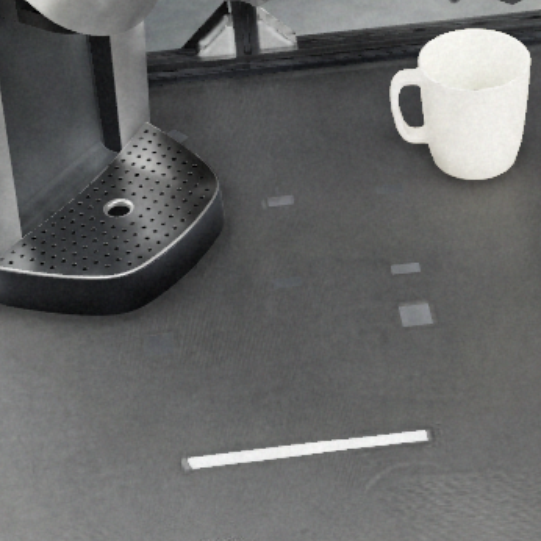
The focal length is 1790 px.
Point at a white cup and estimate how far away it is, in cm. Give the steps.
Position in the image: (472, 132)
Edges: (460, 30), (460, 177)
Span in pixels = 177 - 30 = 147 px
True span: about 10.8 cm
Distance from the camera = focal length * true span / span in pixels = 1790 * 10.8 / 147 = 131.5 cm
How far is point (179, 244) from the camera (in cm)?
121.0
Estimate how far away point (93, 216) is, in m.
1.233
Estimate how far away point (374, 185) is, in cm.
130.1
